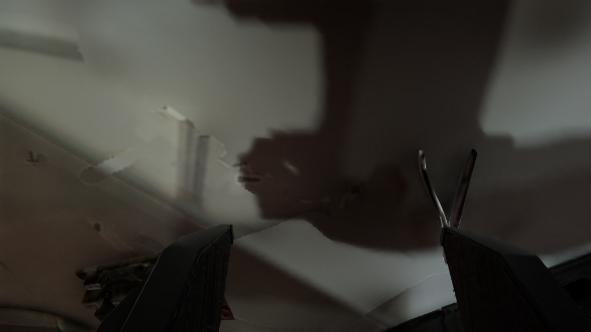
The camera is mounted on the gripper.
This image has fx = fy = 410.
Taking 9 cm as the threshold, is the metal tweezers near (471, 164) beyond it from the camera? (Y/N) Y
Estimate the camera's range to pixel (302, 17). 12.0 cm
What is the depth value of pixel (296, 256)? 19.9 cm
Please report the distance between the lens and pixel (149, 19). 12.0 cm
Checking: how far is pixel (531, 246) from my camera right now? 19.6 cm
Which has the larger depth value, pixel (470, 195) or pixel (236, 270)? Pixel (236, 270)
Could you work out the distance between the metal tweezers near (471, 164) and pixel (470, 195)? 2.5 cm
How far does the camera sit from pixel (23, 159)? 15.6 cm
